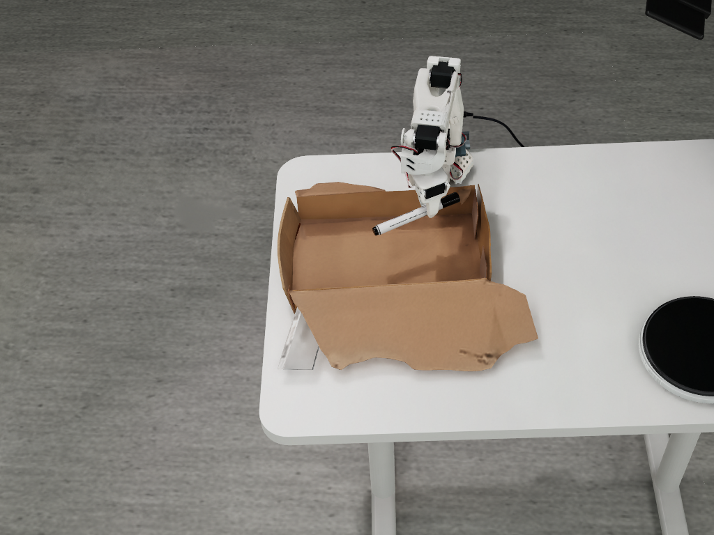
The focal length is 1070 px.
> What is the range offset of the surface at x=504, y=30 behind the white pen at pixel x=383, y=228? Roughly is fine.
5 ft
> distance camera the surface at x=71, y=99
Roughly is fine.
10 ft
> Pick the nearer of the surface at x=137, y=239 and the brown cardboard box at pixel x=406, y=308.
the brown cardboard box at pixel x=406, y=308
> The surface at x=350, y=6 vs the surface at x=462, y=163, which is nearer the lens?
the surface at x=462, y=163
